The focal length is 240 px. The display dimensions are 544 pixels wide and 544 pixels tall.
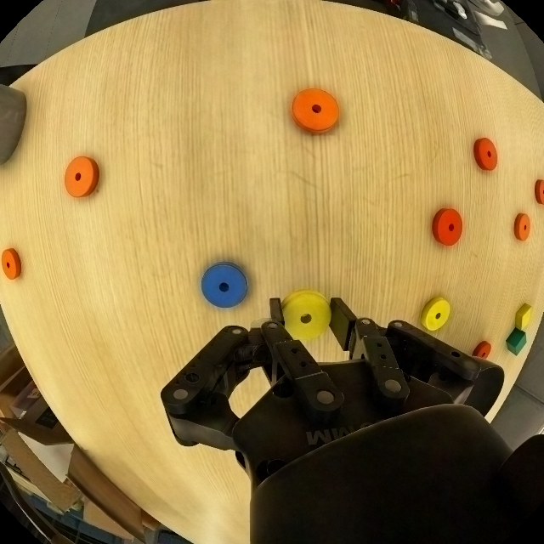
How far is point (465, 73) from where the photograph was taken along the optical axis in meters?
0.15

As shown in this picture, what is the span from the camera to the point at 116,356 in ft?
0.71

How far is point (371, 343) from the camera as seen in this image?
0.10 meters

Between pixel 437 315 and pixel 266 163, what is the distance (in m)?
0.23

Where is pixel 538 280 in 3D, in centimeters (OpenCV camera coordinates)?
(44.7, 1.4, 23.4)

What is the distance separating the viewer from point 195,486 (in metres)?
0.31

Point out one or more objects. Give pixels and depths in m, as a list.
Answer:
- cardboard box (82,472): 0.240 m
- orange disc (310,122): 0.157 m
- blue disc (234,288): 0.191 m
- yellow disc (439,309): 0.213 m

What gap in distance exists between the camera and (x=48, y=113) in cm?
13.6

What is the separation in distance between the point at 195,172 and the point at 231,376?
0.487ft

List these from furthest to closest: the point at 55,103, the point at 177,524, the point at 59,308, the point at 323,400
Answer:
1. the point at 177,524
2. the point at 59,308
3. the point at 55,103
4. the point at 323,400

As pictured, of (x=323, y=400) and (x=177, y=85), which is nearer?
(x=323, y=400)

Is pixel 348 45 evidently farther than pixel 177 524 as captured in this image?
No

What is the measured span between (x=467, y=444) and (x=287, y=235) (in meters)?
0.18

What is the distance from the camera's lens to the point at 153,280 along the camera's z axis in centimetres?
19.5

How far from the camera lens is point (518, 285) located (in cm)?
23.1

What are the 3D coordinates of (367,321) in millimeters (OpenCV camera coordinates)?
(53, 27, 126)

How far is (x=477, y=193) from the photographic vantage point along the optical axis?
7.45 inches

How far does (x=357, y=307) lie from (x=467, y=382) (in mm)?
138
